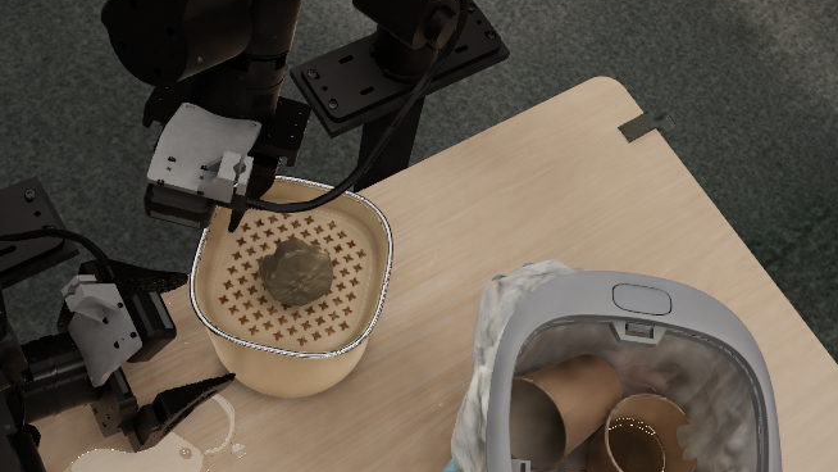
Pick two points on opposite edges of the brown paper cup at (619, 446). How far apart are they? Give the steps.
Real span ≈ 7.1 cm
Opposite edges: (587, 450), (677, 439)
Span in pixels = √((677 - 587)² + (450 - 439)²) = 91 px
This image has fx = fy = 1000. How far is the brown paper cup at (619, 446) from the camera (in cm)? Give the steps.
Depth = focal length × real span / span in pixels = 1000 × 7.1 / 91 = 78.0 cm
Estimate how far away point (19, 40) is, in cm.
166.4
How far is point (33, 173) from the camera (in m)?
1.570
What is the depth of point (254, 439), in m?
0.827
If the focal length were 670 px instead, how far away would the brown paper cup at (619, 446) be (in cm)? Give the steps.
Depth = focal length × real span / span in pixels = 670 × 7.1 / 91 = 52.3 cm
